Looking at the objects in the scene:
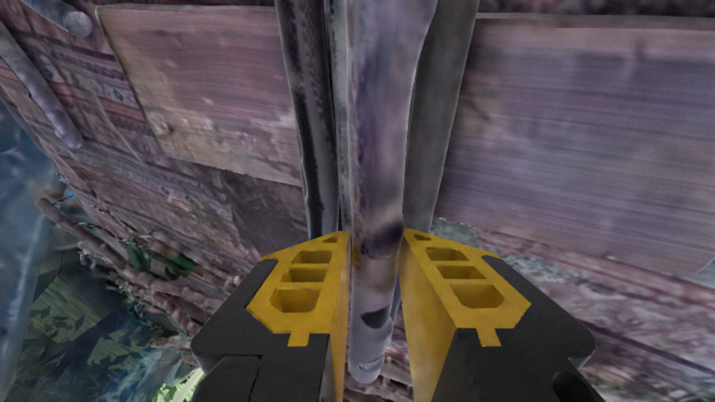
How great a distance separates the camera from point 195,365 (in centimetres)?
64.6

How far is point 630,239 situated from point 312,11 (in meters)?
0.197

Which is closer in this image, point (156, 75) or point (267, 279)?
point (267, 279)

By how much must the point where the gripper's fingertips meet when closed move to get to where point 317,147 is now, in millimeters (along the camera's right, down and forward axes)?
(-29, -46, 37)

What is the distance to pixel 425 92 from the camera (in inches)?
5.37

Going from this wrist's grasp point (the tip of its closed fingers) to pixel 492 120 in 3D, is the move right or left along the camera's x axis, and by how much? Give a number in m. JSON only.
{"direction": "right", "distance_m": 0.063}

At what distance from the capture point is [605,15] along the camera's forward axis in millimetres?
128

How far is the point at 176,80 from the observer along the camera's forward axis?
8.86 inches

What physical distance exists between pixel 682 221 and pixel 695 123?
52 mm

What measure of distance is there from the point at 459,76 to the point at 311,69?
67 millimetres

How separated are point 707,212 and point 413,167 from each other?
0.138 meters

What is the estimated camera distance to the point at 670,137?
0.418 feet

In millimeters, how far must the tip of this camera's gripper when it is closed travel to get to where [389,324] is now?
46

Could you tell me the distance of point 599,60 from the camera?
4.82 inches

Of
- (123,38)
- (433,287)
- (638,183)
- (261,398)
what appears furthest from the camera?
(123,38)

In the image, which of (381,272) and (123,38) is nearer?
(381,272)

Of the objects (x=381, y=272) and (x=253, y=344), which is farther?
(x=381, y=272)

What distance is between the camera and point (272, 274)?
0.258 feet

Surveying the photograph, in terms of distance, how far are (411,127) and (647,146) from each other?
10.6 cm

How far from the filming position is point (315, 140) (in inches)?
6.06

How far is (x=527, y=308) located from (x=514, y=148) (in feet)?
0.382

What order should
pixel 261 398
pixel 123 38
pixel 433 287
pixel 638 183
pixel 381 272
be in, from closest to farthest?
1. pixel 261 398
2. pixel 433 287
3. pixel 381 272
4. pixel 638 183
5. pixel 123 38

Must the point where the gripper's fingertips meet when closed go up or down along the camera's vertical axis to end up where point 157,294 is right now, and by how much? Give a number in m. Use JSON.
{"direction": "down", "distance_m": 0.145}

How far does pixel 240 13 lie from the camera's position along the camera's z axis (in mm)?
174

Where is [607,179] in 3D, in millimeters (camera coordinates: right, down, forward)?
(125, -11, 147)

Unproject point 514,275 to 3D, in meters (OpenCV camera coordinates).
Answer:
(0.041, 0.020, 0.076)

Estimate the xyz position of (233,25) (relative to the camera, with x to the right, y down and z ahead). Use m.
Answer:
(-0.076, -0.108, 0.180)
